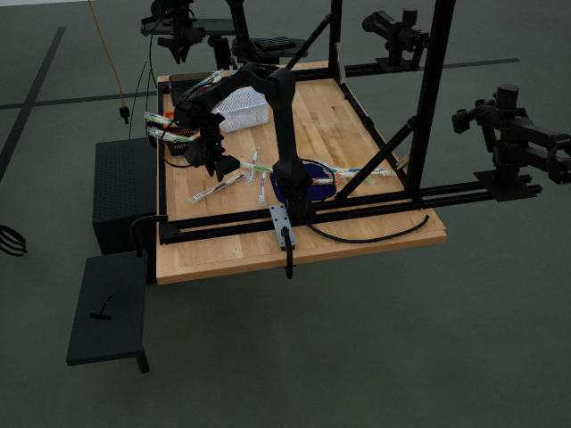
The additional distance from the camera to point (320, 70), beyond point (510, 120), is 2.6 feet.
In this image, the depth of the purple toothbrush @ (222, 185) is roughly 5.1 feet.
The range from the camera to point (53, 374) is 6.3 feet.
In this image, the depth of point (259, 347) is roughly 6.6 feet.
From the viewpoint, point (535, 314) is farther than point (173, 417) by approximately 1.1 feet.
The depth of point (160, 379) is 6.2 feet.
